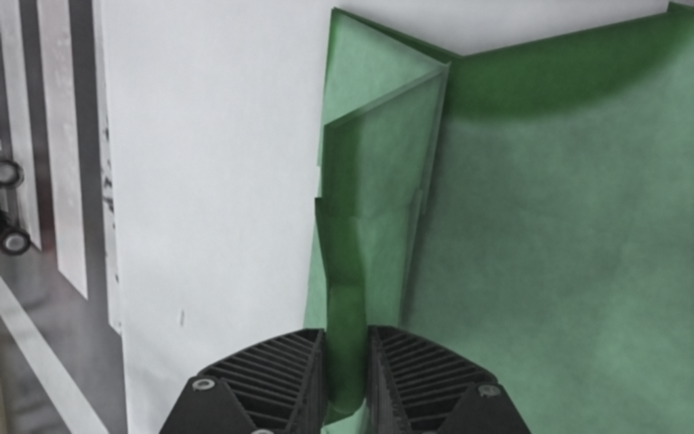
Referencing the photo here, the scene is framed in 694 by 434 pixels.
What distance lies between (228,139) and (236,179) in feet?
0.09

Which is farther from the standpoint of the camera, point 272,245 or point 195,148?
point 195,148

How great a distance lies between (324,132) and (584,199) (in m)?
0.10

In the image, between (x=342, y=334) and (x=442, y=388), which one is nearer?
(x=442, y=388)

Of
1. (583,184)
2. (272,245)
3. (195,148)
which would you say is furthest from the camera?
(195,148)

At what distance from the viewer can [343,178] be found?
0.15 m

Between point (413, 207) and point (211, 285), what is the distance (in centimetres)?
23.2

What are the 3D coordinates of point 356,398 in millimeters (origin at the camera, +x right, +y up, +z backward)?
(3, -55, -151)

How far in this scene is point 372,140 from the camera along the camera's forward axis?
6.37 inches

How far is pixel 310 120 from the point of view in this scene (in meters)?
0.28

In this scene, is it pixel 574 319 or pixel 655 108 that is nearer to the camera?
pixel 655 108

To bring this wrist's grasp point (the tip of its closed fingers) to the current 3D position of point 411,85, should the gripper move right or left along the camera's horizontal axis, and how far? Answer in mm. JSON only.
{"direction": "right", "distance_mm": 22}

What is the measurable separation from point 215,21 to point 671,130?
10.79 inches

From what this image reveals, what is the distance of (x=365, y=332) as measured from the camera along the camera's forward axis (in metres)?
0.15

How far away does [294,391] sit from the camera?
116 mm

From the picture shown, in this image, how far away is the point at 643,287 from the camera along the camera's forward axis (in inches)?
6.47

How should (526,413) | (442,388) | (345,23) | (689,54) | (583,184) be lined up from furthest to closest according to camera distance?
(345,23) > (526,413) > (583,184) > (689,54) > (442,388)

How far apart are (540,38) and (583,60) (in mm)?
21

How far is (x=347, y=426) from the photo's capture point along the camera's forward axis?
0.25 m

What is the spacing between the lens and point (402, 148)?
18.0 cm

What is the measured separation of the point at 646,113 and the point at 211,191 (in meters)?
0.28

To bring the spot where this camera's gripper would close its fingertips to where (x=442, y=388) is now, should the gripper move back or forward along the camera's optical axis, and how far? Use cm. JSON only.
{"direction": "back", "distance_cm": 4.3}

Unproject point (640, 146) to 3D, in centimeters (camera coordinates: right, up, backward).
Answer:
(9.4, 2.3, -15.9)

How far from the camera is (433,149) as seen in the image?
0.20m

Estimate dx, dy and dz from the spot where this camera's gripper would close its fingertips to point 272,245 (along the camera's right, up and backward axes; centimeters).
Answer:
(-4.8, 3.0, -15.8)

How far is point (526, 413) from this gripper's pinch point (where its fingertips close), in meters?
0.09

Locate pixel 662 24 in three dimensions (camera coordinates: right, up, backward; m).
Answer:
(0.096, 0.058, -0.150)
